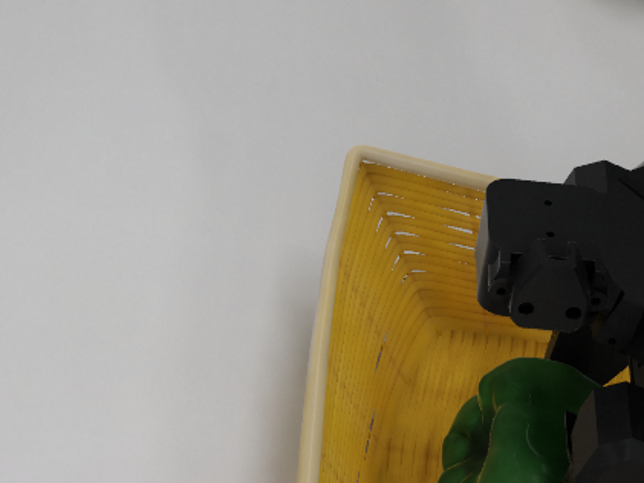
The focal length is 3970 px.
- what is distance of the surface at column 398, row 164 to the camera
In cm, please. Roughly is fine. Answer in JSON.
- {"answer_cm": 165}
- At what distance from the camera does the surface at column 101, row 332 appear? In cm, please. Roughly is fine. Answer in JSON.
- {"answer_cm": 169}
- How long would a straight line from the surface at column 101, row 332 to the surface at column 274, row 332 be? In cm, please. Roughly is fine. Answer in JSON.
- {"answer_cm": 7}
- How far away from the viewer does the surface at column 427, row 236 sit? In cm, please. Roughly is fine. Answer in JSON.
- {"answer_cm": 168}
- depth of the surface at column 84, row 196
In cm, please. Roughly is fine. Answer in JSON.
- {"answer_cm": 172}
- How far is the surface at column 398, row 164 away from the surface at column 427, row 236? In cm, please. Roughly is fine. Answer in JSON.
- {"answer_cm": 4}
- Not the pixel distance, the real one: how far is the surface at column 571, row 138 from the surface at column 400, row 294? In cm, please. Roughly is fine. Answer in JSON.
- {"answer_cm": 14}
